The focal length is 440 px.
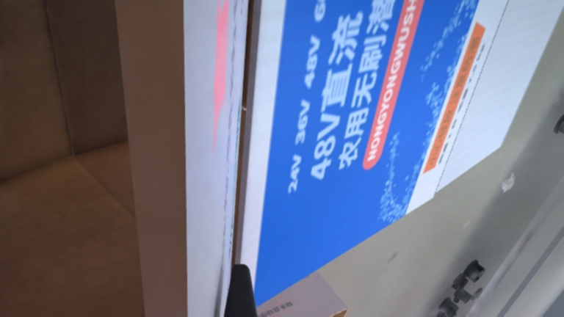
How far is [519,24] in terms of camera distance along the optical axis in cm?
26.7

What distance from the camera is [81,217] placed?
27.8cm

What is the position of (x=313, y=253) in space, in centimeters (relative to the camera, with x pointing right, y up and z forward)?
(1.6, -5.0, 23.1)

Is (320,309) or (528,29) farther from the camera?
(320,309)

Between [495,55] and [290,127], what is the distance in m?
0.165

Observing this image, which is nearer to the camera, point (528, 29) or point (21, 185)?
point (528, 29)

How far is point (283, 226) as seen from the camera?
0.198 m

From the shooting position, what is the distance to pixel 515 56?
0.957ft

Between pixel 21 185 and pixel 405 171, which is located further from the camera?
pixel 21 185

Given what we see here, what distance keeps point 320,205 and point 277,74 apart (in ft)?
0.273

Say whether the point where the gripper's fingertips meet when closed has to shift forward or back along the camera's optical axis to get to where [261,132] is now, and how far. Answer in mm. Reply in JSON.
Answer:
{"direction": "forward", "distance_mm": 52}

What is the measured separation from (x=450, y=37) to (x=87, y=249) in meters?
0.225

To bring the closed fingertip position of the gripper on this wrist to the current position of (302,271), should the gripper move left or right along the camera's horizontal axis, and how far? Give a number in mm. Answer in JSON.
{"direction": "right", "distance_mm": 26}

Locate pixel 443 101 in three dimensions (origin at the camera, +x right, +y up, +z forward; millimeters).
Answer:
(91, 32, 247)

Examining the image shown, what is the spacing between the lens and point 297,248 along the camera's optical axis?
21.7 centimetres

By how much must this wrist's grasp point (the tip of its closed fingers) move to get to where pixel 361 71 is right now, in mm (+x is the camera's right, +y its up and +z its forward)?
(48, 64, 74)

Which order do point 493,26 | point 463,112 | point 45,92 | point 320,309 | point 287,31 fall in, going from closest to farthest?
point 287,31 → point 493,26 → point 463,112 → point 45,92 → point 320,309

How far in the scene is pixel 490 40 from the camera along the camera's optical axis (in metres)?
0.248

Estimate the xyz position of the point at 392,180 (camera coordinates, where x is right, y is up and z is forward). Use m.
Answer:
(0.064, -0.013, 0.253)

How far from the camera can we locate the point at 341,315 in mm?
800

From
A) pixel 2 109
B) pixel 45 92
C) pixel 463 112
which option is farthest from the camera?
pixel 45 92

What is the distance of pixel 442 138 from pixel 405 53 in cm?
9.4

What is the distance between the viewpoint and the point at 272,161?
0.170 m

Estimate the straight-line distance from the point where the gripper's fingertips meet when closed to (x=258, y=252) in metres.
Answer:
0.091

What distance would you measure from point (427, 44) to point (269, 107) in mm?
95

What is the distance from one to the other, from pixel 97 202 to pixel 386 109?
0.664ft

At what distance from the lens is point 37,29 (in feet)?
0.979
